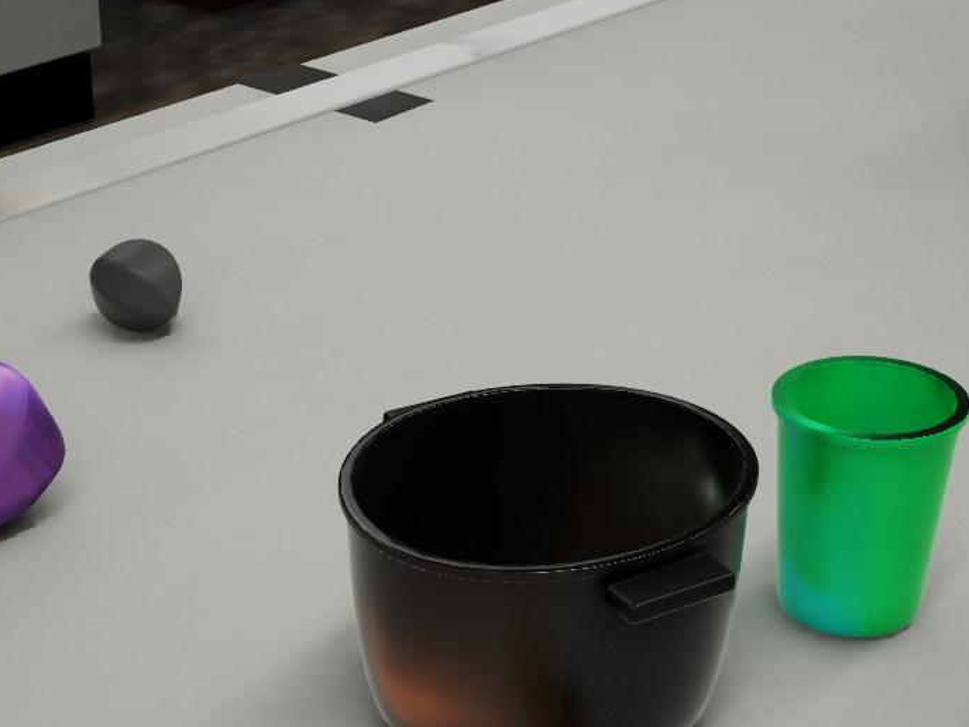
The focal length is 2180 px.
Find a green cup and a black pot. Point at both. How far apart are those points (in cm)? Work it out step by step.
Green cup: pixel (851, 446), depth ~ 65.1 cm
Black pot: pixel (498, 555), depth ~ 69.4 cm
Gap across the image ~ 10.9 cm
Depth gap = 69.4 - 65.1 = 4.3 cm
Total distance = sqrt(gap across the image**2 + depth gap**2) = sqrt(10.9**2 + 4.3**2) = 11.7 cm
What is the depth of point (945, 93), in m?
1.201
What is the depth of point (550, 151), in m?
1.107
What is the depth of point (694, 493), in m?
0.659
